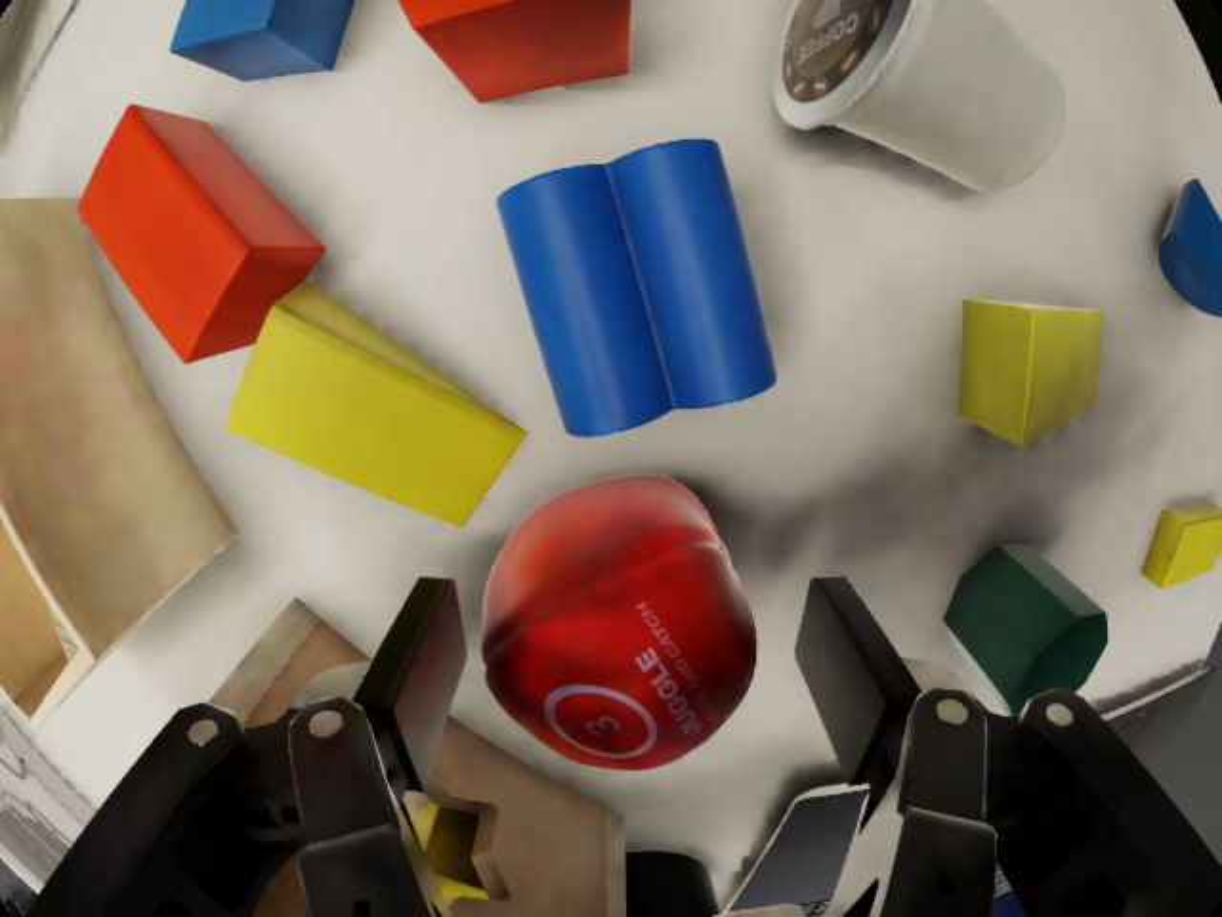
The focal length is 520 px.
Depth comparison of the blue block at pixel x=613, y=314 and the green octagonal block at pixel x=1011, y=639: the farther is the green octagonal block.
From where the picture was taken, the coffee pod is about six centimetres away.
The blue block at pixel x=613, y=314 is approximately three centimetres in width.
